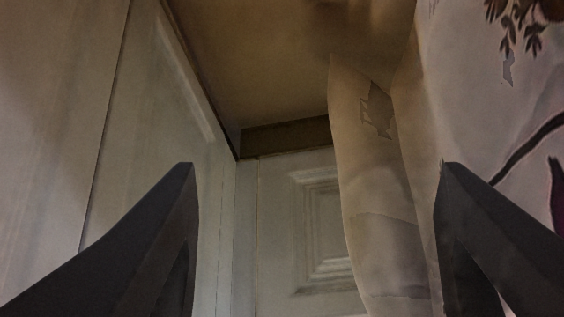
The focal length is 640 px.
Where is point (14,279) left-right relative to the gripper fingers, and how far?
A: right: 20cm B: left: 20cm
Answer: B
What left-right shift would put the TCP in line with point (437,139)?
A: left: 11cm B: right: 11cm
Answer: B
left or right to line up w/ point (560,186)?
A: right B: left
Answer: A
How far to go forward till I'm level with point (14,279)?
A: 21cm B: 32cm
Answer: A
